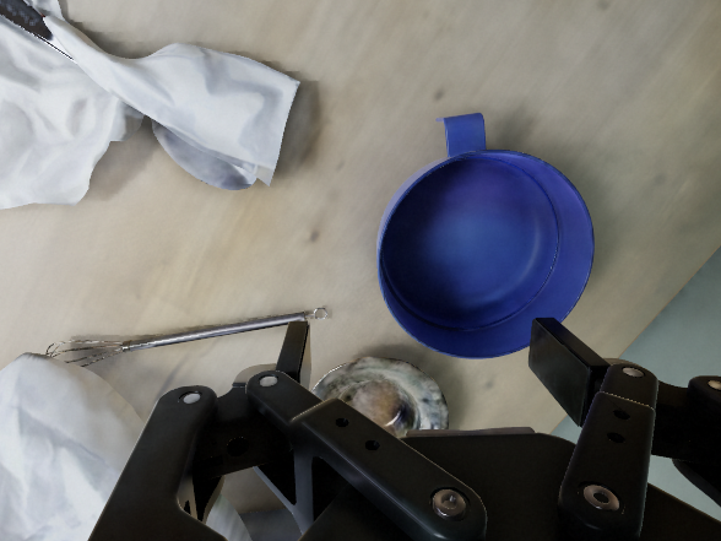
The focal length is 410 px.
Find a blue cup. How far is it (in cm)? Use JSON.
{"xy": [454, 241], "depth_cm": 24.3}
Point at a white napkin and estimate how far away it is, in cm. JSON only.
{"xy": [25, 145], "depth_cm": 22.1}
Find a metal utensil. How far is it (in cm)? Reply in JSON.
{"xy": [247, 325], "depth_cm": 25.1}
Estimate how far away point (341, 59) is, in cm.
22.0
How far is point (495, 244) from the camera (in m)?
0.24
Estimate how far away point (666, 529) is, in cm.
7.0
